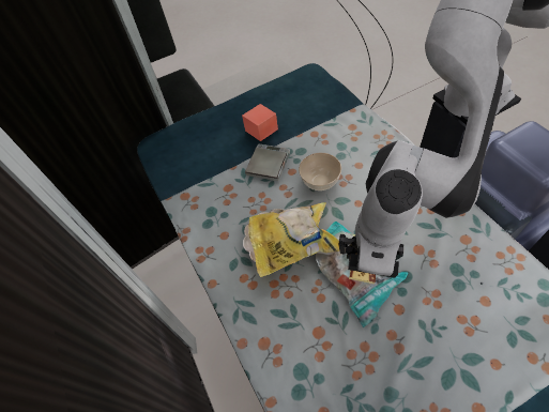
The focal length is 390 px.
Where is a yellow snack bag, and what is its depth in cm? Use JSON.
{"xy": [298, 235], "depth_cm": 93.5}
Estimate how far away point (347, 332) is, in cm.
86.3
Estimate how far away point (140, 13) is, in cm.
163.1
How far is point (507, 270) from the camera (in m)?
0.915
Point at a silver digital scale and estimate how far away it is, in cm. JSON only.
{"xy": [261, 158], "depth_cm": 114.5}
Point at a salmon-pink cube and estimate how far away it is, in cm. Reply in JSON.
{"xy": [263, 126], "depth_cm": 117.8}
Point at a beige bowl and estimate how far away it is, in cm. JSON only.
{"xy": [323, 169], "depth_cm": 111.4}
